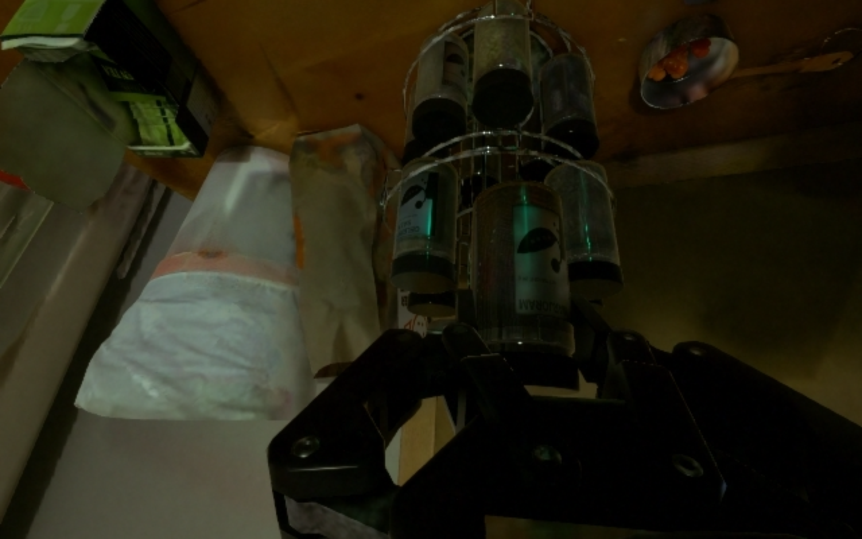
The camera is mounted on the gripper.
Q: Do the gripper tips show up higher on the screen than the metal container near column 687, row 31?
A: no
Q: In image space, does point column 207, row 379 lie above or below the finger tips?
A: below
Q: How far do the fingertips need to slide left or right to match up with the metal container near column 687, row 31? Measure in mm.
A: right: 155 millimetres
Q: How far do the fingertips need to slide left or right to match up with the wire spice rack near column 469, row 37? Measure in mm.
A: left: 19 millimetres
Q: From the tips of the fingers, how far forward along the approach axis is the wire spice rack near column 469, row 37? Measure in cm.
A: 21 centimetres
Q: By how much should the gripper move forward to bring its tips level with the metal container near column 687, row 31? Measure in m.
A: 0.19 metres
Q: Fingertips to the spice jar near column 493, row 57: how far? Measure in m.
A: 0.19 metres
